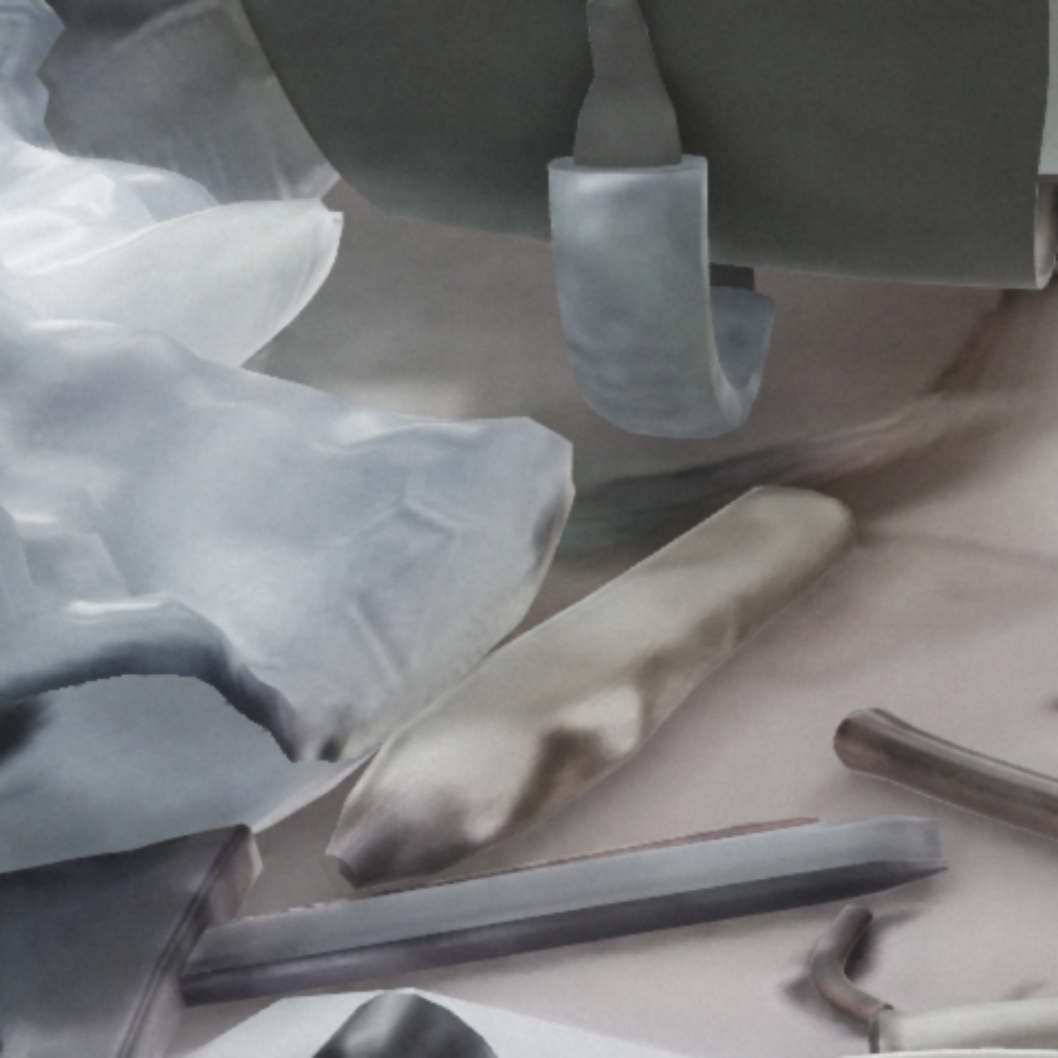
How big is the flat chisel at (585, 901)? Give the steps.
Physical size ≈ 11.1 cm
Opposite edges: (183, 968), (943, 842)
Size in pixels = √((943 - 183)² + (968 - 842)²) = 770 px
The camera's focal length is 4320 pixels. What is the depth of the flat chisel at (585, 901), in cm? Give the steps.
Distance = focal length · physical size / size in pixels = 4320 · 11.1 / 770 = 62.3 cm
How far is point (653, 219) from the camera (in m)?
0.693
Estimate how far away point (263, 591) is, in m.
0.659
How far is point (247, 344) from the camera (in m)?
0.785
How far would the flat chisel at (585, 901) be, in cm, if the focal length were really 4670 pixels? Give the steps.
Distance = focal length · physical size / size in pixels = 4670 · 11.1 / 770 = 67.3 cm
